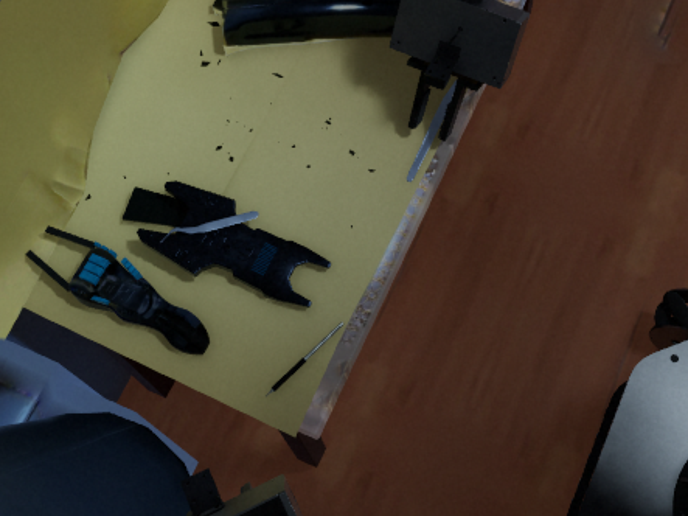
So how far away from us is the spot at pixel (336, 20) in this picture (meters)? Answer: 1.27 metres
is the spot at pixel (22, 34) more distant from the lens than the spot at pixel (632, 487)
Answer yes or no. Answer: No
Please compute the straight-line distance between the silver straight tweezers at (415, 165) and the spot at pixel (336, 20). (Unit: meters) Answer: 0.22 metres
